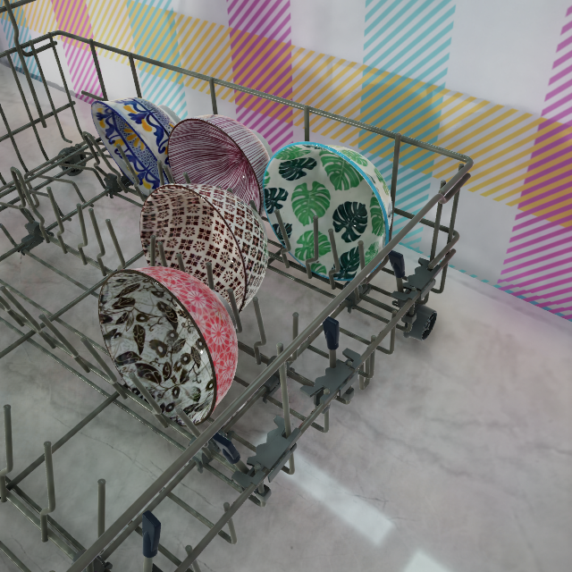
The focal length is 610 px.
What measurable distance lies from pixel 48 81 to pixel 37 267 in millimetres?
485

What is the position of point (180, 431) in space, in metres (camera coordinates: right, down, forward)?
(-0.073, 0.100, 0.425)

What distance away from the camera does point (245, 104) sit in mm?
711

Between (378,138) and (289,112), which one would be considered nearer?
(378,138)

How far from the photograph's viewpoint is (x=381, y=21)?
541 mm

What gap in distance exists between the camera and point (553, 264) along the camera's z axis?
21.64 inches

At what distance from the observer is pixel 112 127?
63.7 cm

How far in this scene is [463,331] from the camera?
542mm

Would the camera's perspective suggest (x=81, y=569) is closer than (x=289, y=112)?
Yes

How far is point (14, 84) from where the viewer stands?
974 millimetres

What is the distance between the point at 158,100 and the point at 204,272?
38.7 cm

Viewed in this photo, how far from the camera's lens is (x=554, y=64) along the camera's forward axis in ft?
1.512

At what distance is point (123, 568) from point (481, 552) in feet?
0.762

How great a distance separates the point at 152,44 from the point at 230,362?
1.714ft

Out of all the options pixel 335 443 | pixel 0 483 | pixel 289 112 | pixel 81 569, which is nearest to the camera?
pixel 81 569

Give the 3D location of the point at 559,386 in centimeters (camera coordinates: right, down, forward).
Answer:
(21.9, 8.1, 49.3)

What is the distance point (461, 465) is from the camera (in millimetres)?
445

